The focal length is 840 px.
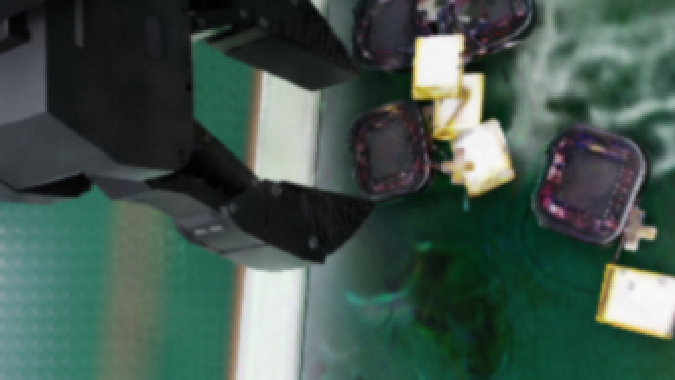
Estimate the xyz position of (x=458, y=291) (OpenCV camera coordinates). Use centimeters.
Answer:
(5.4, 4.5, 37.9)

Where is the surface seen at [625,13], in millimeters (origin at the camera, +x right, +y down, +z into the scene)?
(122, -75, 355)

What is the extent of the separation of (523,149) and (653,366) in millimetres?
105

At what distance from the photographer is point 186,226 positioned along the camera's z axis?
291mm

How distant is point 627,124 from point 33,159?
0.236 metres

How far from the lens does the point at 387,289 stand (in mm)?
399

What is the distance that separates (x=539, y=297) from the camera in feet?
1.178

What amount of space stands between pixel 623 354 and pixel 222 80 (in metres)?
0.262

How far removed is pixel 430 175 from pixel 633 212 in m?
0.092

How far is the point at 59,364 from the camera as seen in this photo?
20.46 inches

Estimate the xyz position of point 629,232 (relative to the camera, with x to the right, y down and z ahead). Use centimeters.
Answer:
(11.6, 1.7, 33.5)

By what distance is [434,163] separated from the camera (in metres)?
0.388

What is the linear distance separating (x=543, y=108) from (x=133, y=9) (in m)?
0.199

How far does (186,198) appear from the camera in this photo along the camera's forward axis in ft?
0.892

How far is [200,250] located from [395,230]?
12.6cm

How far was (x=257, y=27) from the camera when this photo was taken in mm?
315

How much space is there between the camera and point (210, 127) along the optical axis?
0.479 m

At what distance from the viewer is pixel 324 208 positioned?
0.332 m
